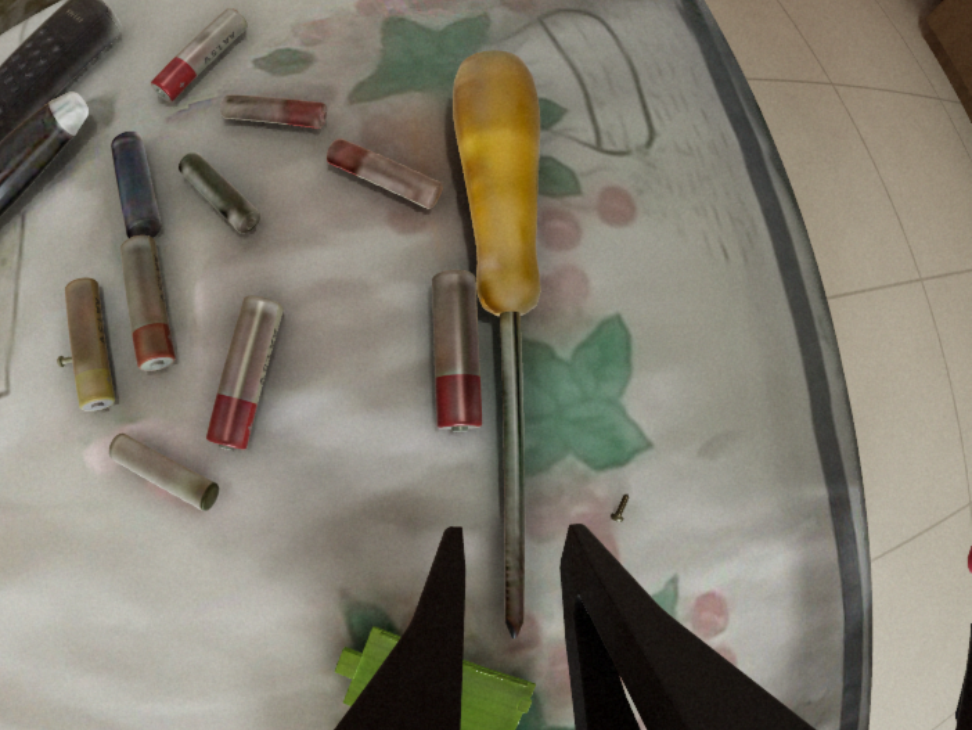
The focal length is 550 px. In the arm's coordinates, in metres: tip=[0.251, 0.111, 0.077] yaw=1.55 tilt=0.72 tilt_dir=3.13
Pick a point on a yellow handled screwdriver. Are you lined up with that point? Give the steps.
Yellow handled screwdriver: at (499, 126)
Spot straight below the gripper: (490, 519)
Error right in the picture ≈ 0.003 m
Error up in the picture ≈ 0.122 m
Picture right, in the arm's axes = (cos(yaw), sin(yaw)) = (cos(1.55), sin(1.55)) = (0.021, 1.000)
Picture up, in the arm's axes = (-sin(yaw), cos(yaw)) = (-1.000, 0.021)
Move = error right × picture right + error up × picture up = 0.003 × (0.021, 1.000) + 0.122 × (-1.000, 0.021) = (-0.122, 0.006) m
Goal = tip + move = (0.251, 0.111) + (-0.122, 0.006) = (0.129, 0.117) m
Length of the move = √((-0.122)² + 0.006²) = 0.122 m
Lined up (within 0.02 m)? 0.122 ≥ 0.02, so no
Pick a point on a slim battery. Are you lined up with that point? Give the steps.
Slim battery: at (298, 112)
Spot straight below the gripper: (490, 519)
Error right in the picture ≈ -0.068 m
Error up in the picture ≈ 0.147 m
Picture right, in the arm's axes = (cos(yaw), sin(yaw)) = (cos(1.55), sin(1.55)) = (0.021, 1.000)
Picture up, in the arm's axes = (-sin(yaw), cos(yaw)) = (-1.000, 0.021)
Move = error right × picture right + error up × picture up = -0.068 × (0.021, 1.000) + 0.147 × (-1.000, 0.021) = (-0.148, -0.065) m
Goal = tip + move = (0.251, 0.111) + (-0.148, -0.065) = (0.103, 0.046) m
Length of the move = √((-0.148)² + (-0.065)²) = 0.162 m
Lined up (within 0.02 m)? 0.162 ≥ 0.02, so no
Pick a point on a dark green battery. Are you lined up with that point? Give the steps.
Dark green battery: at (233, 200)
Spot straight below the gripper: (490, 519)
Error right in the picture ≈ -0.088 m
Error up in the picture ≈ 0.109 m
Picture right, in the arm's axes = (cos(yaw), sin(yaw)) = (cos(1.55), sin(1.55)) = (0.021, 1.000)
Picture up, in the arm's axes = (-sin(yaw), cos(yaw)) = (-1.000, 0.021)
Move = error right × picture right + error up × picture up = -0.088 × (0.021, 1.000) + 0.109 × (-1.000, 0.021) = (-0.111, -0.086) m
Goal = tip + move = (0.251, 0.111) + (-0.111, -0.086) = (0.140, 0.025) m
Length of the move = √((-0.111)² + (-0.086)²) = 0.140 m
Lined up (within 0.02 m)? 0.140 ≥ 0.02, so no
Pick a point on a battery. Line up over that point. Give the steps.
Battery: at (151, 340)
Spot straight below the gripper: (490, 519)
Error right in the picture ≈ -0.112 m
Error up in the picture ≈ 0.059 m
Picture right, in the arm's axes = (cos(yaw), sin(yaw)) = (cos(1.55), sin(1.55)) = (0.021, 1.000)
Picture up, in the arm's axes = (-sin(yaw), cos(yaw)) = (-1.000, 0.021)
Move = error right × picture right + error up × picture up = -0.112 × (0.021, 1.000) + 0.059 × (-1.000, 0.021) = (-0.061, -0.111) m
Goal = tip + move = (0.251, 0.111) + (-0.061, -0.111) = (0.190, 0.000) m
Length of the move = √((-0.061)² + (-0.111)²) = 0.127 m
Lined up before moving (within 0.02 m)? 0.127 ≥ 0.02, so no
